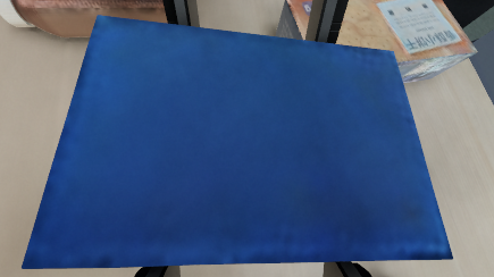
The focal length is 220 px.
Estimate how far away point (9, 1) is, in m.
0.20
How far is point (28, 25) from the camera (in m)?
0.22
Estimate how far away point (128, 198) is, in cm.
7.9
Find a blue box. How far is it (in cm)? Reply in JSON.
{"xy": [207, 167], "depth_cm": 8.6}
